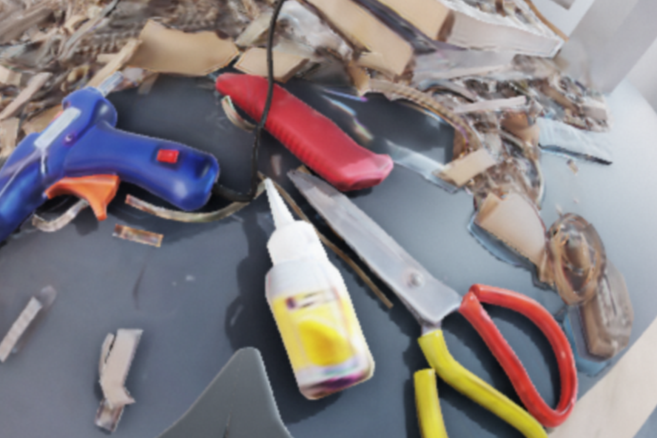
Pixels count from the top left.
Which is closer, the blue hot glue gun @ <74, 134> or the short offcut @ <11, 335>, to the gripper fingertips? Return JSON. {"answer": "short offcut"}
Which is closer, the spot at pixel <71, 381> or the spot at pixel <71, 8>, to the gripper fingertips? Return JSON. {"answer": "spot at pixel <71, 381>"}
How far ahead along the tool axis is the spot at pixel <373, 239> from the TCP? (in millimetres) Return JSON. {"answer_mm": 110}
The spot at pixel <373, 239> is to the right of the end effector, true? Return JSON. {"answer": true}
